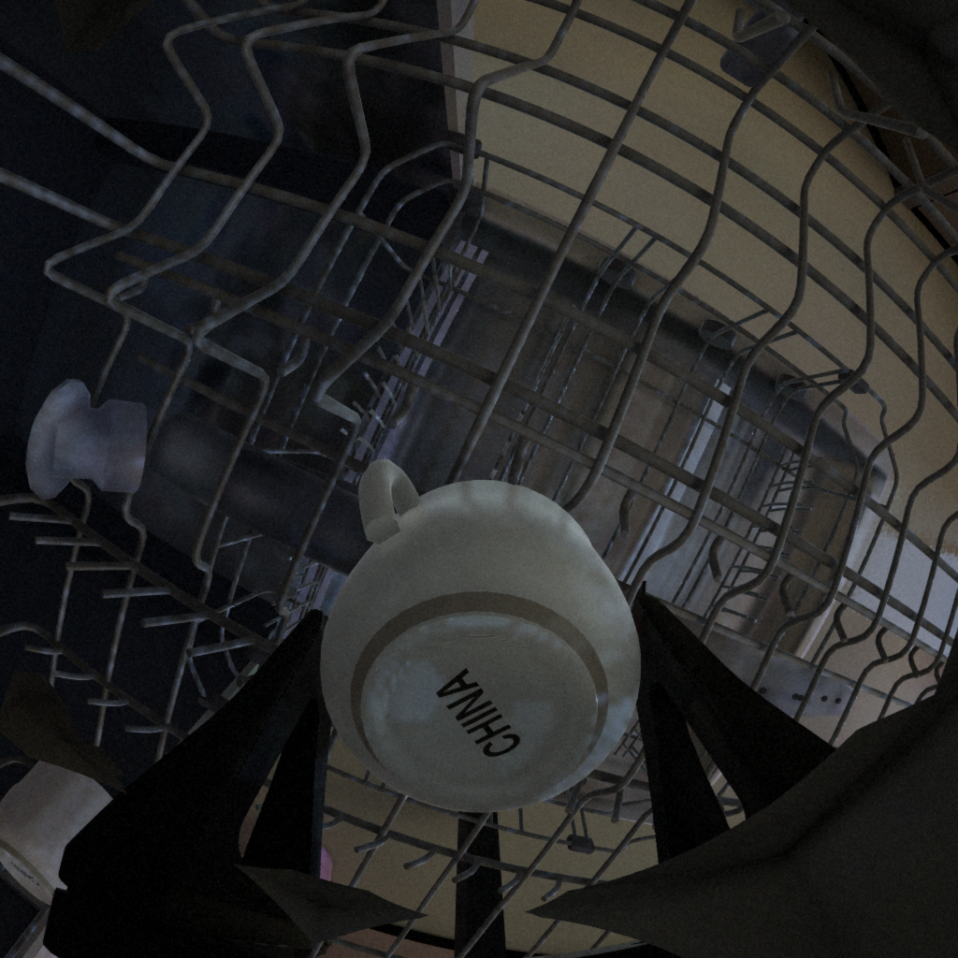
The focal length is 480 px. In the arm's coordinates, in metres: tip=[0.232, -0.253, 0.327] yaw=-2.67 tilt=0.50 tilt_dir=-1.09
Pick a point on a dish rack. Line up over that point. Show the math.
Dish rack: at (616, 273)
Spot straight below the gripper: (475, 466)
Gap right in the image ≈ 0.128 m
Gap up in the image ≈ 0.178 m
Image right, in the arm's axes = (cos(yaw), sin(yaw)) = (cos(-2.67), sin(-2.67)) = (-0.891, -0.454)
Image up, in the arm's axes = (-sin(yaw), cos(yaw)) = (0.454, -0.891)
Move = gap right × image right + gap up × image up = 0.128 × (-0.891, -0.454) + 0.178 × (0.454, -0.891) = (-0.033, -0.217) m
Goal = tip + move = (0.232, -0.253) + (-0.033, -0.217) = (0.199, -0.470) m
Length of the move = √((-0.033)² + (-0.217)²) = 0.219 m
Lined up already (within 0.02 m)? 0.219 ≥ 0.02, so no
